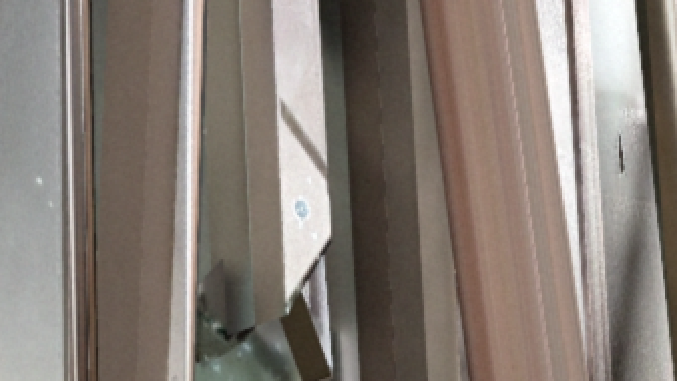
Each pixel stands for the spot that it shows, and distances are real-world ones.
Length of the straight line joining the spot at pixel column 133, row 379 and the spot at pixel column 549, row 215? 0.23m
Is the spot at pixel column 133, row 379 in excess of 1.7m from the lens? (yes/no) Yes
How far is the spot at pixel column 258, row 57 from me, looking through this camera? 2.74m
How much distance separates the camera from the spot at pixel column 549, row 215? 2.77m
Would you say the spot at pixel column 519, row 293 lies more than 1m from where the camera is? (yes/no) Yes
